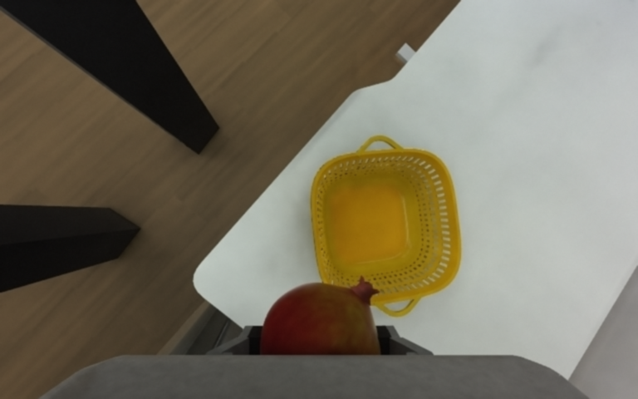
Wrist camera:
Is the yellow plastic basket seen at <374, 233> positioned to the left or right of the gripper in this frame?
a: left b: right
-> b
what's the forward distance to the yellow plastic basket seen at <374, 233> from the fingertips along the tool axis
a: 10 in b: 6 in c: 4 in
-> a
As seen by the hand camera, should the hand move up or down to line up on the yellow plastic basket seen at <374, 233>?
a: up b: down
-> a
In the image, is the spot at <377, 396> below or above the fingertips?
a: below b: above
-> a
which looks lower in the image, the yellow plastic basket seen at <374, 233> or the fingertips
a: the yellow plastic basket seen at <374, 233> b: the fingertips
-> b
